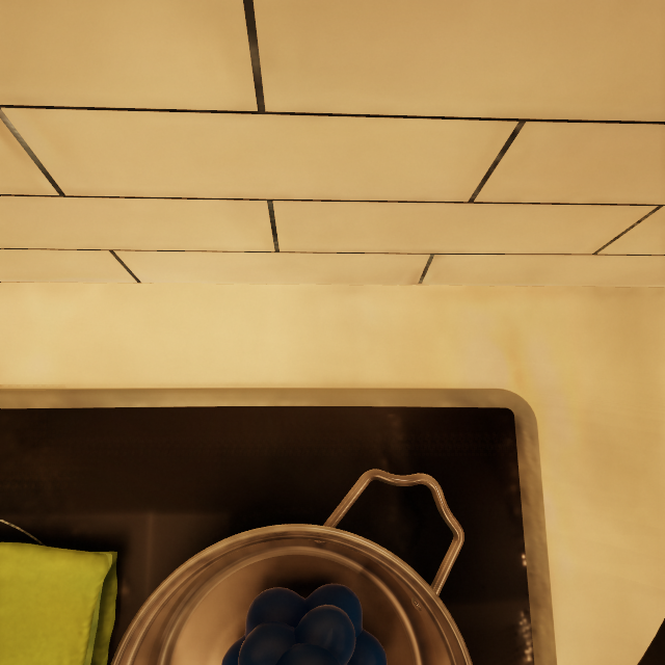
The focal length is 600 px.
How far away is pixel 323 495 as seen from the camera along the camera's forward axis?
0.650ft

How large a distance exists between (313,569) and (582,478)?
0.097m

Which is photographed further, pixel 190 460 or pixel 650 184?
pixel 190 460

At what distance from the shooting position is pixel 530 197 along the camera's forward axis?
0.149 m

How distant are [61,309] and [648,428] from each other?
0.692 feet

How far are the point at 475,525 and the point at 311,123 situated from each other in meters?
0.143

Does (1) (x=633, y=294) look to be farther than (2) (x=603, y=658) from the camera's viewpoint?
Yes

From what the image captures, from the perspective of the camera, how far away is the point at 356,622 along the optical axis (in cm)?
17.5

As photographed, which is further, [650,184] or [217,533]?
[217,533]

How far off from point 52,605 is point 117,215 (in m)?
0.114

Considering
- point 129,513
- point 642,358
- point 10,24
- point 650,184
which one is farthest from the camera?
point 642,358

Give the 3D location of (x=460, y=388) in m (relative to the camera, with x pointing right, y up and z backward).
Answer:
(0.045, -0.019, -0.211)

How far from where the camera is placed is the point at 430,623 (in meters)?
0.175

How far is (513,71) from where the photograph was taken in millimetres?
101

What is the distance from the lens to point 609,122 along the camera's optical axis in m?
0.116

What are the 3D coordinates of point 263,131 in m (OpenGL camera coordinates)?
(-0.014, 0.039, -0.118)

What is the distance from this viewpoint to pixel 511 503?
201 millimetres

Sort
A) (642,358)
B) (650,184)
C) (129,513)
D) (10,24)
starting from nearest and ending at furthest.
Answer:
(10,24) → (650,184) → (129,513) → (642,358)

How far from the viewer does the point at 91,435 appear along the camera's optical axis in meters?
0.198

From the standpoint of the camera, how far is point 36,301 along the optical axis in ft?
0.690

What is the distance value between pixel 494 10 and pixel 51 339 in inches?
6.98

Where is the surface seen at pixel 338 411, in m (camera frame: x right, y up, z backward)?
(0.002, -0.027, -0.204)

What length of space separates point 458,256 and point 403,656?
126mm
